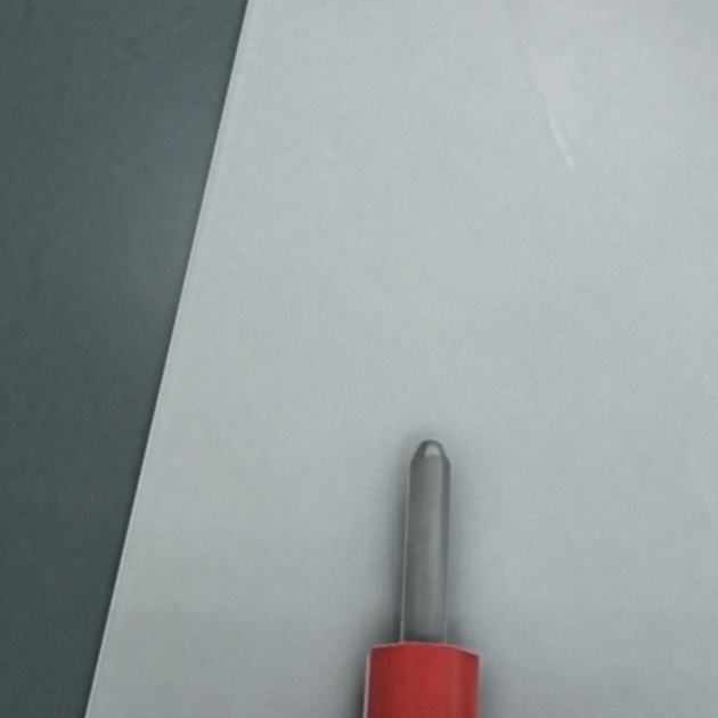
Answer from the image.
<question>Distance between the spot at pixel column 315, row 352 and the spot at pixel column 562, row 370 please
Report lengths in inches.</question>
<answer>1.8 in</answer>
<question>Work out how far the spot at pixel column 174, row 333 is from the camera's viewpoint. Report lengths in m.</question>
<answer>0.201 m</answer>
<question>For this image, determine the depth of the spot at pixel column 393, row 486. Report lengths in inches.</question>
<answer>7.5 in</answer>
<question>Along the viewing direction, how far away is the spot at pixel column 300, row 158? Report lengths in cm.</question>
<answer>21.9 cm</answer>
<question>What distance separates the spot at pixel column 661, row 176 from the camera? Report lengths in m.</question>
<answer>0.226 m</answer>
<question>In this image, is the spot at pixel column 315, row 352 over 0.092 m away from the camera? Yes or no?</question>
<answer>yes</answer>
